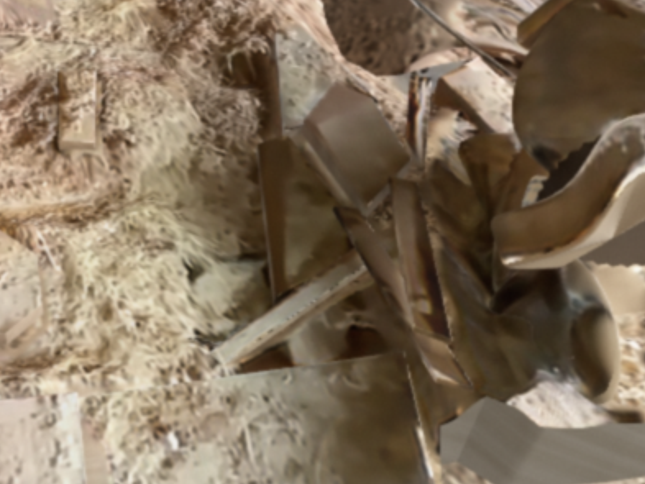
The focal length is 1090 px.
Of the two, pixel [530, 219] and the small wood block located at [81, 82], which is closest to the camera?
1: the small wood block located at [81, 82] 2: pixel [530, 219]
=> 2
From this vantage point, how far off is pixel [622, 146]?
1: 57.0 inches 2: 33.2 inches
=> 2
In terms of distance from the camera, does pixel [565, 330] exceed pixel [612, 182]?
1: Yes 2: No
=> 1
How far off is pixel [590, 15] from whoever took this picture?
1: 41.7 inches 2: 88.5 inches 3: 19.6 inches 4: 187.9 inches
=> 1
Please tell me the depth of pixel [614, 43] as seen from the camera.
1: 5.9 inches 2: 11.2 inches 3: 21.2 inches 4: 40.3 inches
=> 4
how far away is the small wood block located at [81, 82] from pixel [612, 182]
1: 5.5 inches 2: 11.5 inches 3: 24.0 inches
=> 3
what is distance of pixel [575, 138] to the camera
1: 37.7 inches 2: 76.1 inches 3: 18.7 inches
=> 1
